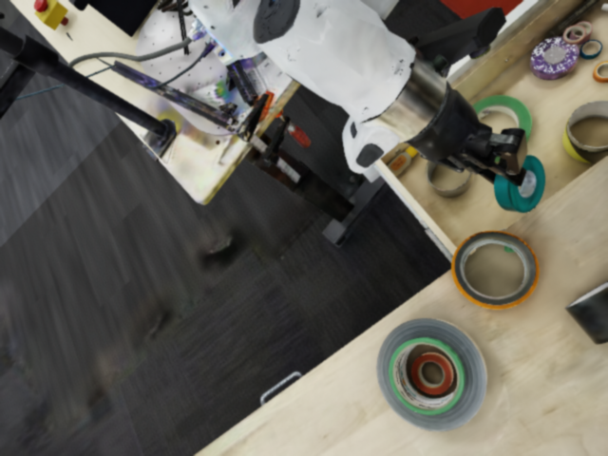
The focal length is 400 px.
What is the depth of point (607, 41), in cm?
68.9
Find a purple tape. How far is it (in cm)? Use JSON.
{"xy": [548, 56], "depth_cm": 70.5}
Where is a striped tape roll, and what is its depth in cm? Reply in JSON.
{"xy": [576, 147], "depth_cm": 63.7}
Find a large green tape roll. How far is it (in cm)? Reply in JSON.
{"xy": [495, 104], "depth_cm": 72.2}
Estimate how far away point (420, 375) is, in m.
0.554
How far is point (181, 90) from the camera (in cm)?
86.8
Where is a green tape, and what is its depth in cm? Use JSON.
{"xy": [457, 361], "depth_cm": 48.4}
